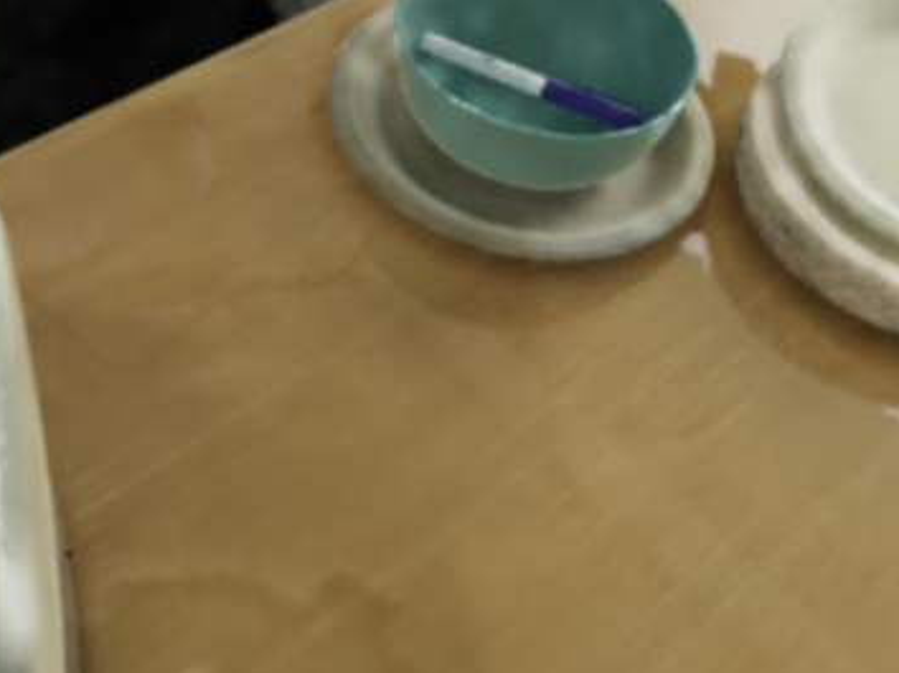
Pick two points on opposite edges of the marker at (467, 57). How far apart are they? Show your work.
Real size ≈ 7.5 cm
Edge pixels: (421, 39), (543, 87)
Apparent size = √((543 − 421)² + (87 − 39)²) = 131 px
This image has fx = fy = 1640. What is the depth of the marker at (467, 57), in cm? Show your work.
Distance from the camera = focal length × real size / apparent size = 1640 × 7.5 / 131 = 93.9 cm
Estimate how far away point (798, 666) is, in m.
0.742
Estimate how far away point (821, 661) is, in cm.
74.6
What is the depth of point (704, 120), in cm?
95.5
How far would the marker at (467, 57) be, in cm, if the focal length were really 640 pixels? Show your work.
Distance from the camera = focal length × real size / apparent size = 640 × 7.5 / 131 = 36.6 cm
